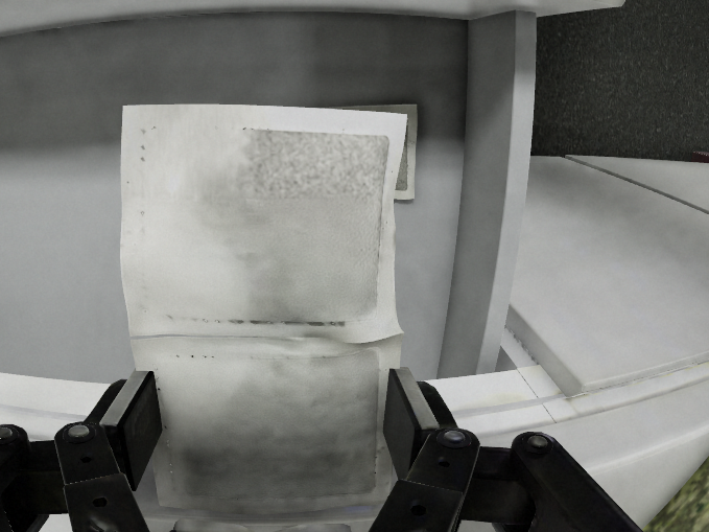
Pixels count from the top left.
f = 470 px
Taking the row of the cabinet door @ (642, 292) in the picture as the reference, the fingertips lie below it.
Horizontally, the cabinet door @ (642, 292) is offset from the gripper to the right.
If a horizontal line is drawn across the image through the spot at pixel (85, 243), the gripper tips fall below it.
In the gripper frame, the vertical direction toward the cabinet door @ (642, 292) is down.
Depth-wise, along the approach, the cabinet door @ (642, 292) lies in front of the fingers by 6.0 inches.
